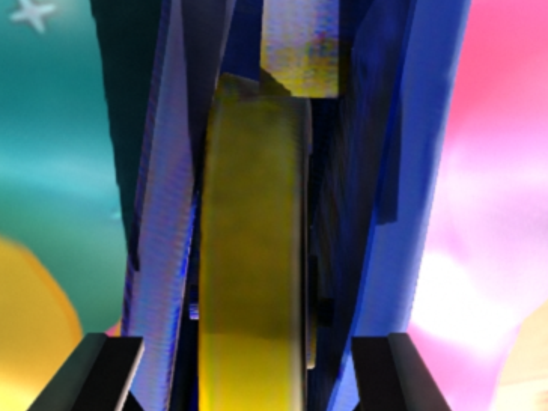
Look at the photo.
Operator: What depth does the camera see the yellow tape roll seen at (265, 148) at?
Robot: approx. 173 mm
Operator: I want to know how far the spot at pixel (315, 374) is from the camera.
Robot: approx. 222 mm
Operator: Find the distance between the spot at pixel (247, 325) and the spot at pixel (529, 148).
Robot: approx. 135 mm
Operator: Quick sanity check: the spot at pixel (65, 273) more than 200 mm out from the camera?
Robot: yes
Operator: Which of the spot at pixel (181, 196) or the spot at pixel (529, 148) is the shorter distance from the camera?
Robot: the spot at pixel (181, 196)
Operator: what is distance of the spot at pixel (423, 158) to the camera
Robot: approx. 176 mm
